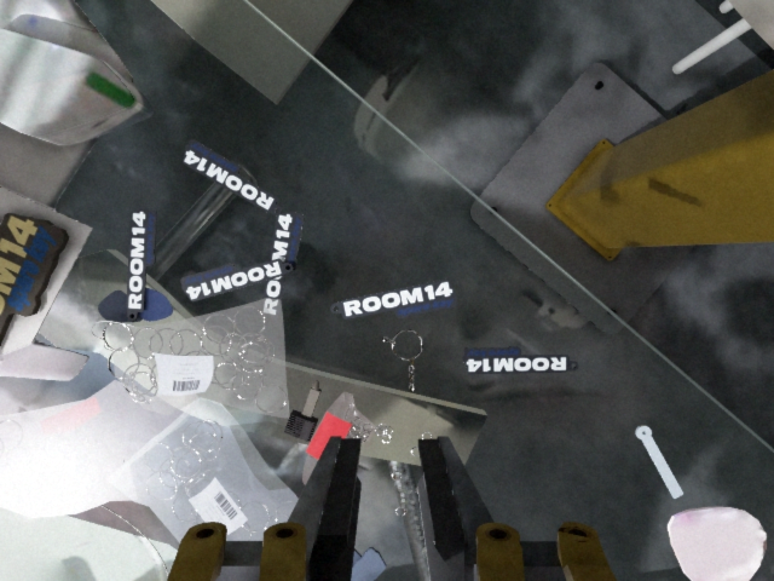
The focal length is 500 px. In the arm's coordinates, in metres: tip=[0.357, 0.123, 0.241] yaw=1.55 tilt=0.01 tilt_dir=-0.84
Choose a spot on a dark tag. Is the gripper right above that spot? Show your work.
Dark tag: at (215, 168)
Going straight down, the gripper lands at: (389, 356)
Gap right in the picture ≈ -0.134 m
Gap up in the picture ≈ 0.148 m
Picture right, in the arm's axes = (cos(yaw), sin(yaw)) = (cos(1.55), sin(1.55)) = (0.021, 1.000)
Picture up, in the arm's axes = (-sin(yaw), cos(yaw)) = (-1.000, 0.021)
Move = gap right × picture right + gap up × picture up = -0.134 × (0.021, 1.000) + 0.148 × (-1.000, 0.021) = (-0.151, -0.131) m
New position = tip + move = (0.357, 0.123) + (-0.151, -0.131) = (0.206, -0.008) m
Length of the move = √((-0.151)² + (-0.131)²) = 0.200 m
Lined up (within 0.02 m)? 0.200 ≥ 0.02, so no
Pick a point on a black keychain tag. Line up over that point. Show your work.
Black keychain tag: at (370, 304)
Going straight down, the gripper lands at: (389, 356)
Gap right in the picture ≈ -0.014 m
Gap up in the picture ≈ 0.042 m
Picture right, in the arm's axes = (cos(yaw), sin(yaw)) = (cos(1.55), sin(1.55)) = (0.021, 1.000)
Picture up, in the arm's axes = (-sin(yaw), cos(yaw)) = (-1.000, 0.021)
Move = gap right × picture right + gap up × picture up = -0.014 × (0.021, 1.000) + 0.042 × (-1.000, 0.021) = (-0.042, -0.013) m
New position = tip + move = (0.357, 0.123) + (-0.042, -0.013) = (0.315, 0.110) m
Length of the move = √((-0.042)² + (-0.013)²) = 0.044 m
Already lined up (within 0.02 m)? 0.044 ≥ 0.02, so no
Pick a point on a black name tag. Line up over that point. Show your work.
Black name tag: at (203, 287)
Going straight down, the gripper lands at: (389, 356)
Gap right in the picture ≈ -0.146 m
Gap up in the picture ≈ 0.056 m
Picture right, in the arm's axes = (cos(yaw), sin(yaw)) = (cos(1.55), sin(1.55)) = (0.021, 1.000)
Picture up, in the arm's axes = (-sin(yaw), cos(yaw)) = (-1.000, 0.021)
Move = gap right × picture right + gap up × picture up = -0.146 × (0.021, 1.000) + 0.056 × (-1.000, 0.021) = (-0.059, -0.145) m
New position = tip + move = (0.357, 0.123) + (-0.059, -0.145) = (0.298, -0.022) m
Length of the move = √((-0.059)² + (-0.145)²) = 0.157 m
Already lined up (within 0.02 m)? 0.157 ≥ 0.02, so no
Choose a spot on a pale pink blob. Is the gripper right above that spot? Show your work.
Pale pink blob: at (731, 550)
Going straight down, the gripper lands at: (389, 356)
Gap right in the picture ≈ 0.278 m
Gap up in the picture ≈ -0.159 m
Picture right, in the arm's axes = (cos(yaw), sin(yaw)) = (cos(1.55), sin(1.55)) = (0.021, 1.000)
Picture up, in the arm's axes = (-sin(yaw), cos(yaw)) = (-1.000, 0.021)
Move = gap right × picture right + gap up × picture up = 0.278 × (0.021, 1.000) + (-0.159) × (-1.000, 0.021) = (0.165, 0.275) m
New position = tip + move = (0.357, 0.123) + (0.165, 0.275) = (0.522, 0.398) m
Length of the move = √(0.165² + 0.275²) = 0.321 m
Lined up (within 0.02 m)? 0.321 ≥ 0.02, so no
